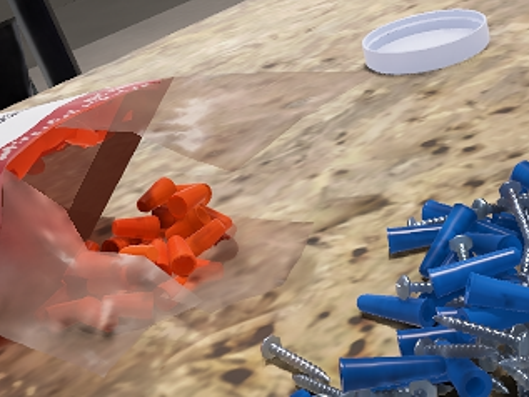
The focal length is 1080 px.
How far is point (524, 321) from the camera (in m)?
0.308
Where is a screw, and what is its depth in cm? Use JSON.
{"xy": [506, 192], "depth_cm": 36.1}
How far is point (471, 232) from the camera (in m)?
0.371
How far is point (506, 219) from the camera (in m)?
0.369
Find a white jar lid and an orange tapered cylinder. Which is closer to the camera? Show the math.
White jar lid: pixel (424, 30), depth ≈ 62.3 cm
Orange tapered cylinder: pixel (154, 194), depth ≈ 42.4 cm
Compare the depths: 42.4 < 62.3
Answer: orange tapered cylinder
